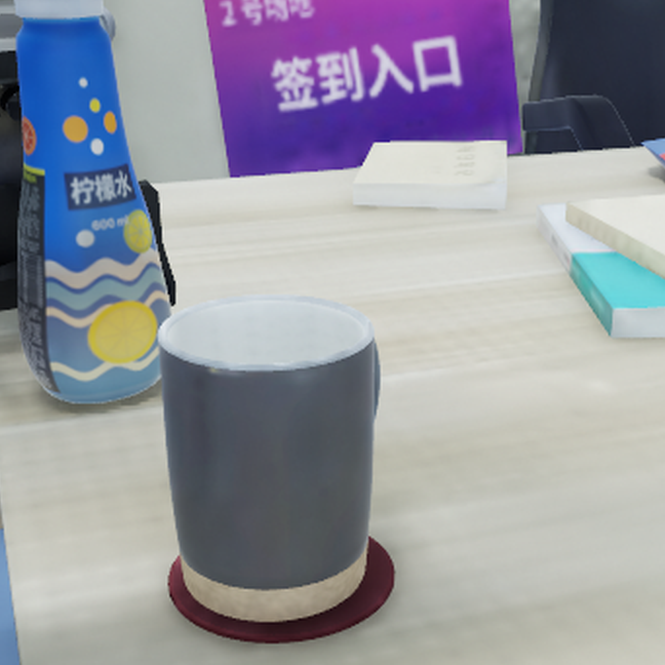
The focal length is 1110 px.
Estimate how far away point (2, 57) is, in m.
0.606
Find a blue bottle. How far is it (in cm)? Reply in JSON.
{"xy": [86, 178], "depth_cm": 54.7}
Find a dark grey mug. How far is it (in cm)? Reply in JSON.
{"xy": [301, 550], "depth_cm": 40.4}
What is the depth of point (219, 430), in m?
0.382
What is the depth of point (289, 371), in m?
0.371
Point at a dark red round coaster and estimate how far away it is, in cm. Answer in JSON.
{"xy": [316, 626], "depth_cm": 41.5}
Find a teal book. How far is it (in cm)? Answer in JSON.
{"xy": [617, 281], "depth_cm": 73.8}
